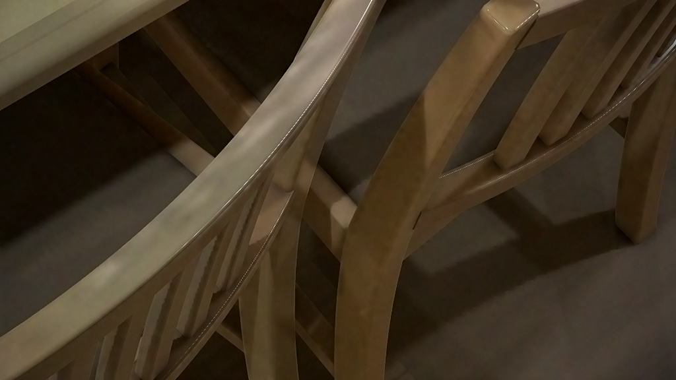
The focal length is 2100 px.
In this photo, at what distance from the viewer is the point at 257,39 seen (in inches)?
67.81

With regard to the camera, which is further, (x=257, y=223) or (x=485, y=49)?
(x=257, y=223)

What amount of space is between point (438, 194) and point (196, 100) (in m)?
0.65

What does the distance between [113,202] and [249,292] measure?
17.8cm

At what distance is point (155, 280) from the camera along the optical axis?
1163 millimetres

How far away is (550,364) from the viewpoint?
2081 mm

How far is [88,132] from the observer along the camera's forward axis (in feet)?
5.48

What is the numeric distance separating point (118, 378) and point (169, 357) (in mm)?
119

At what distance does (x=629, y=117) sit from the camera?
200.3 centimetres

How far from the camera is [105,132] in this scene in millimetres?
1672

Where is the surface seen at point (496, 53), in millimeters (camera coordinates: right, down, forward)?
(96, -83, 1274)

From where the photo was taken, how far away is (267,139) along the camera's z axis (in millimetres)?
1188

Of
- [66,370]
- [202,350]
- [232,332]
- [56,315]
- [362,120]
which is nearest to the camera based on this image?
[56,315]

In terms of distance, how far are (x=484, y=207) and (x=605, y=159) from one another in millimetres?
142

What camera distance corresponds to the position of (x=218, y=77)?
1717 mm

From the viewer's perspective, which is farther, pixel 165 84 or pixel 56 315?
pixel 165 84

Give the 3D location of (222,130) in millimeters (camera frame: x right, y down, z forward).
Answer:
(-120, -61, 2165)

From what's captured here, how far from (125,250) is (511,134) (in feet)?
1.54

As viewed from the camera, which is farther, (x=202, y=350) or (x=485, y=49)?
(x=202, y=350)

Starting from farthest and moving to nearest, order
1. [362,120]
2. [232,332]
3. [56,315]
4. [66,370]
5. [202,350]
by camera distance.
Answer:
[202,350] > [232,332] > [362,120] > [66,370] > [56,315]

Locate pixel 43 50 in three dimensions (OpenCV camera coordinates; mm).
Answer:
(-187, -89, 1332)

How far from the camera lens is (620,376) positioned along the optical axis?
208.1 cm

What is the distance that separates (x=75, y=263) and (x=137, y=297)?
46.4 cm
